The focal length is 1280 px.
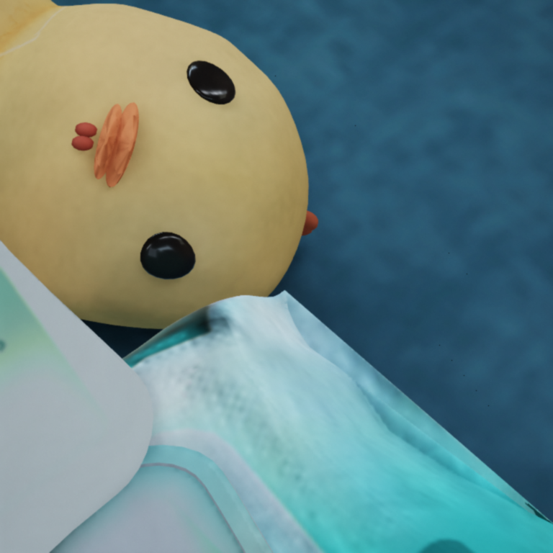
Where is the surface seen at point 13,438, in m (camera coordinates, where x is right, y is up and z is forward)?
(-0.041, -0.025, 0.199)

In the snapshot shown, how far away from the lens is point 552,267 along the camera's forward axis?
0.409 meters

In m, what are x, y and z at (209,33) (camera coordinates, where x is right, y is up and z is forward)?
(-0.019, 0.068, 0.358)

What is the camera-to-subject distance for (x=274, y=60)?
0.470m

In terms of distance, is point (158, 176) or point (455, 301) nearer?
point (158, 176)

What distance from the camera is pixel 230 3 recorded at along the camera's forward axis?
491 mm

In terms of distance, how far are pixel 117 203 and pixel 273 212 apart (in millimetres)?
45

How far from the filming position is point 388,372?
1.261ft

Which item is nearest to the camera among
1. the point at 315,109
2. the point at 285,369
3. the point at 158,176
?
the point at 285,369

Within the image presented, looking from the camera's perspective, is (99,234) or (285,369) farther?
(99,234)

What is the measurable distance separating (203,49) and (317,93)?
4.52 inches

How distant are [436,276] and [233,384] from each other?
200 mm

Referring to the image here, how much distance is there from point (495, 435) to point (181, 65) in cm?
13.8

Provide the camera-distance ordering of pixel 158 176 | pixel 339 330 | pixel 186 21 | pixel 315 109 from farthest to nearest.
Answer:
pixel 186 21 > pixel 315 109 > pixel 339 330 > pixel 158 176

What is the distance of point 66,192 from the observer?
0.328 m

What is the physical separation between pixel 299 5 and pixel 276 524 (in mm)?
317

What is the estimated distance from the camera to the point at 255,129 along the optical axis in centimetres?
34.5

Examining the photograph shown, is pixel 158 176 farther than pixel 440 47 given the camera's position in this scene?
No

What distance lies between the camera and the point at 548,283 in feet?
1.329

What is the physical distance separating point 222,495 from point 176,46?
170 mm

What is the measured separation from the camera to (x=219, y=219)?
33.8 cm

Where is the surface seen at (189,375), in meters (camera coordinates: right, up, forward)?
(-0.015, -0.017, 0.221)

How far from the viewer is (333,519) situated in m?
0.203
